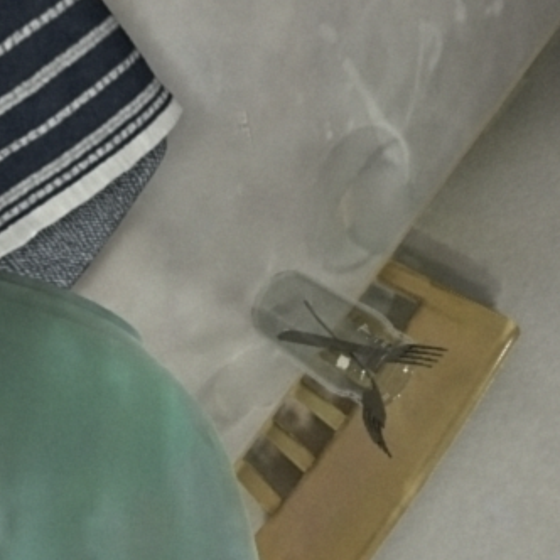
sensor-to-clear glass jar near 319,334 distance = 380 mm
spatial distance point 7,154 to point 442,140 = 470 mm
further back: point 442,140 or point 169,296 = point 442,140
